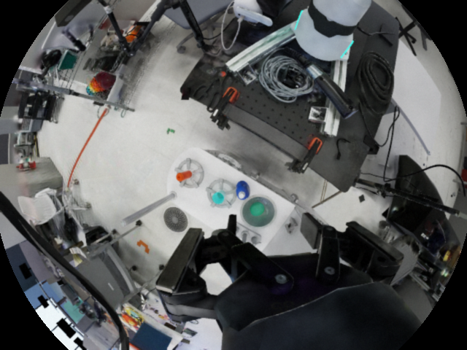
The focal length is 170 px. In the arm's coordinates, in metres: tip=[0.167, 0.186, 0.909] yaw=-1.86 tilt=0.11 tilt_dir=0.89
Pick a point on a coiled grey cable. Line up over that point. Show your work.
Coiled grey cable: pixel (282, 87)
Where the gripper would land: (257, 163)
Gap right in the image ≈ 0.058 m
Gap up in the image ≈ 0.243 m
Image right, in the arm's axes = (cos(yaw), sin(yaw)) = (cos(-1.86), sin(-1.86)) = (-0.285, -0.958)
Image up, in the arm's axes = (-sin(yaw), cos(yaw)) = (0.958, -0.285)
Move = gap right * image right + gap up * image up = 0.058 * (-0.285, -0.958) + 0.243 * (0.958, -0.285) = (0.216, -0.125) m
New position = tip + move = (0.167, 0.186) + (0.216, -0.125) = (0.383, 0.061) m
Distance to move = sqrt(0.216^2 + (-0.125)^2) = 0.250 m
Lined up before the move (within 0.02 m)? 0.250 >= 0.02, so no
